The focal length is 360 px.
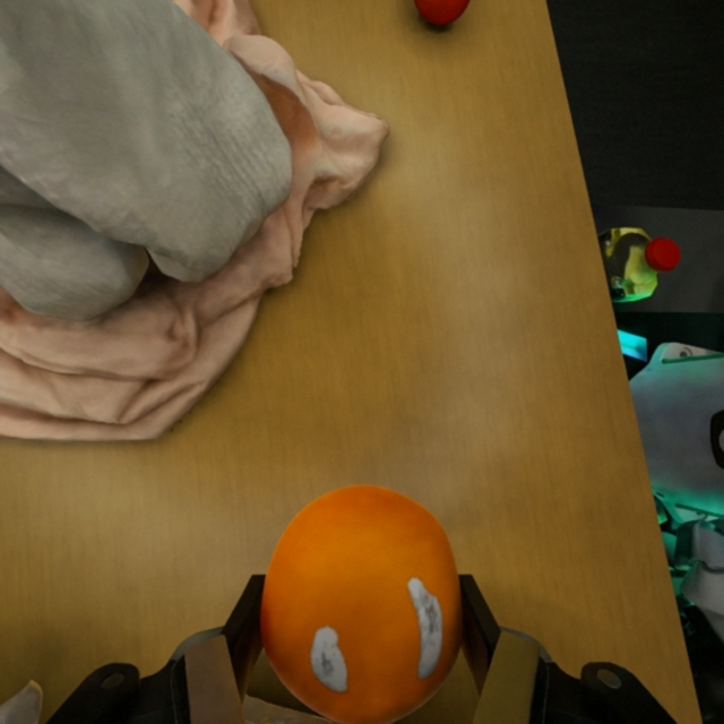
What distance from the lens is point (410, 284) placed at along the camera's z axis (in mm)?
259

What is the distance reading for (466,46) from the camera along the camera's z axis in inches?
11.20

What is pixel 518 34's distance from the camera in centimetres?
29.2

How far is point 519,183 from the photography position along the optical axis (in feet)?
0.913

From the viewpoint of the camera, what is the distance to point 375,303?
0.254m

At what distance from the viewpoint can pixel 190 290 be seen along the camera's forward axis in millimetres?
211

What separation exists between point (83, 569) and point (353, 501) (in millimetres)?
198

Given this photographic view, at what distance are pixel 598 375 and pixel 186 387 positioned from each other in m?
0.290

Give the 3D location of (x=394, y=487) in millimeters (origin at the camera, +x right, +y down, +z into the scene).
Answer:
(22, 85, 243)

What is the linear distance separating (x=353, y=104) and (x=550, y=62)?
0.171 metres

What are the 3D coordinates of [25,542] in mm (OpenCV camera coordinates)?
(-199, 107, 212)

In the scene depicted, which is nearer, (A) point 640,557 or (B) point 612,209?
(A) point 640,557

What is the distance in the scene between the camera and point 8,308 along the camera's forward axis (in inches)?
7.55

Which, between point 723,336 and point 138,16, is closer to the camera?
point 138,16

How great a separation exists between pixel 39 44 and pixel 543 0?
0.378 metres

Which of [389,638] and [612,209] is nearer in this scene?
[389,638]

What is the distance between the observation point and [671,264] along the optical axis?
14.02 inches
